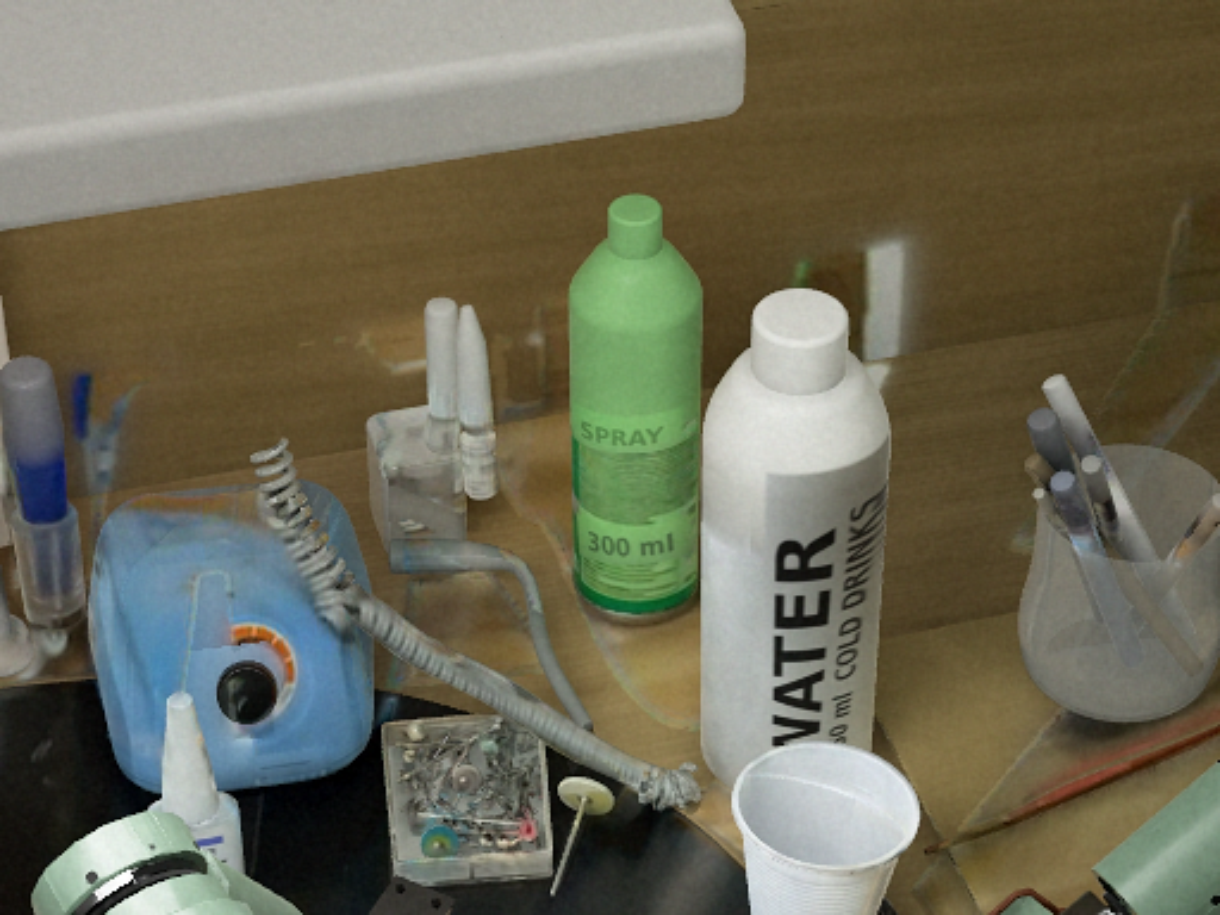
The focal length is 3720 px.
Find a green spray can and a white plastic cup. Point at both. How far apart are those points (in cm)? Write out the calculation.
Green spray can: pixel (646, 318), depth ≈ 164.7 cm
White plastic cup: pixel (823, 842), depth ≈ 160.0 cm
Difference in the image plane ≈ 23.9 cm
Depth difference = 164.7 - 160.0 = 4.7 cm
Straight-line distance = sqrt(difference in the image plane^2 + depth difference^2) = sqrt(23.9^2 + 4.7^2) = 24.4 cm
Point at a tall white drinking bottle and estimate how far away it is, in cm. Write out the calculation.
Location: (811, 418)
Edge pixels: (700, 538), (883, 542)
Span in pixels = sqrt((883 - 700)^2 + (542 - 538)^2) = 183 px
Physical span ≈ 7.8 cm
Distance = focal length * physical span / span in pixels = 3720 * 7.8 / 183 = 158.6 cm
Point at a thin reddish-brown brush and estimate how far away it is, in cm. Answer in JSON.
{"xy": [1090, 787], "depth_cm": 165.1}
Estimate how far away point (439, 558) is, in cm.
177.1
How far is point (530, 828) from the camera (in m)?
1.62
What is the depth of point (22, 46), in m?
0.97
